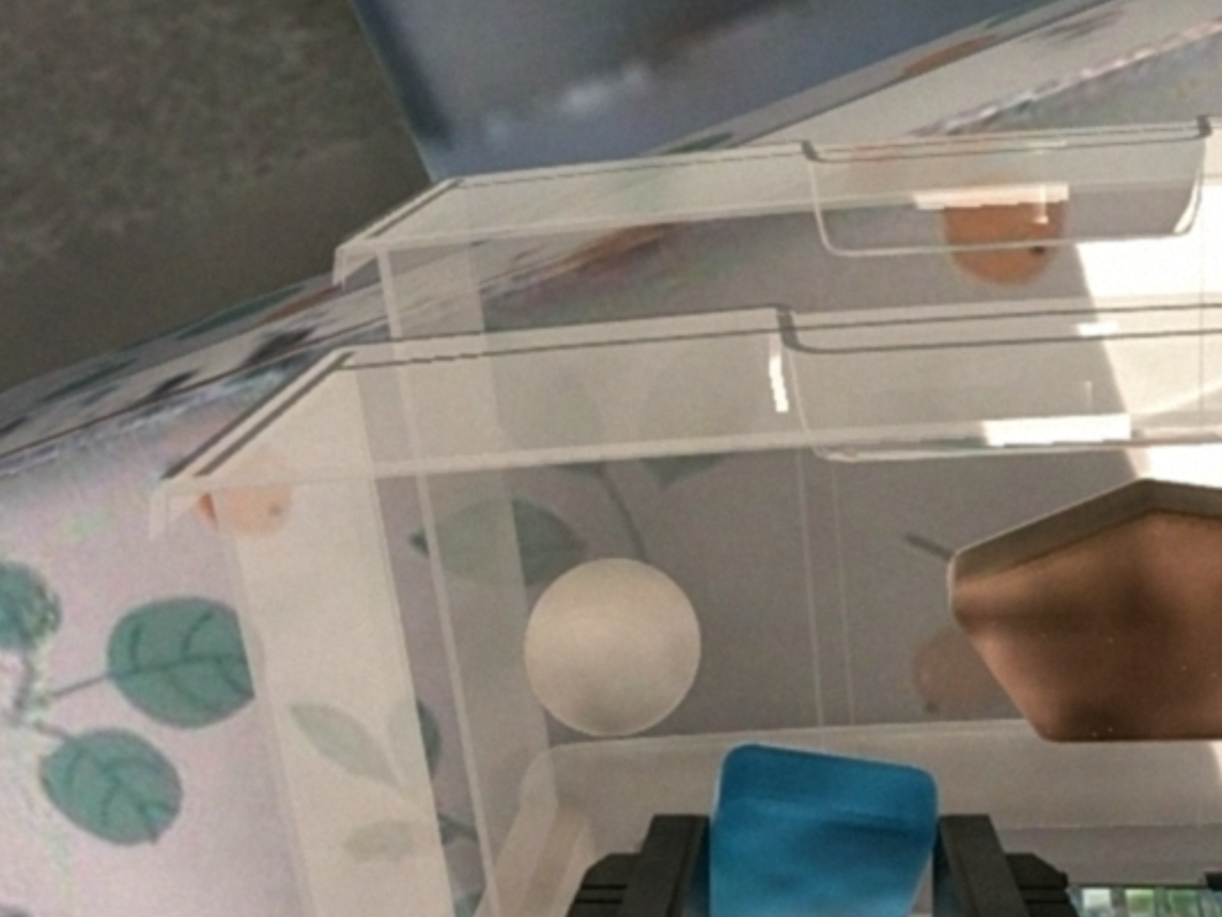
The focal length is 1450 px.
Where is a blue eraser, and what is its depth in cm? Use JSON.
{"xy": [848, 819], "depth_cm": 17.2}
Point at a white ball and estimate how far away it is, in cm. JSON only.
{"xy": [607, 653], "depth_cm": 19.8}
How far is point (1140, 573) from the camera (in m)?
0.198
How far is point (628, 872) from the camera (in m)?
0.169
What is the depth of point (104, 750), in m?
0.320
